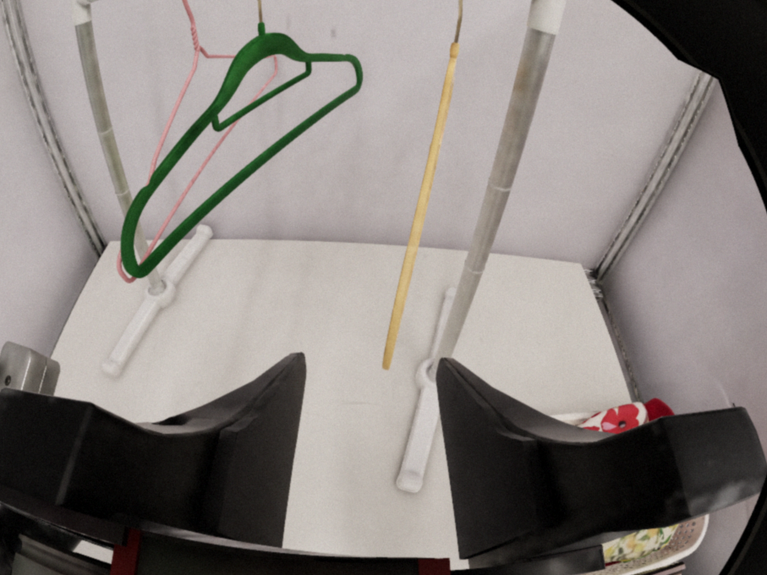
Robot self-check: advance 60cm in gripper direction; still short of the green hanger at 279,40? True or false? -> false
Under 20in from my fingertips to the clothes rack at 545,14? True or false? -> true
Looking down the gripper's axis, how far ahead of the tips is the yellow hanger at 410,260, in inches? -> roughly 3.1in
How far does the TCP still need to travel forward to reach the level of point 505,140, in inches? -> roughly 8.5in
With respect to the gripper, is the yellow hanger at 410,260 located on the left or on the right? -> right
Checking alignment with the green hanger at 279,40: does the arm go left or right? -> left
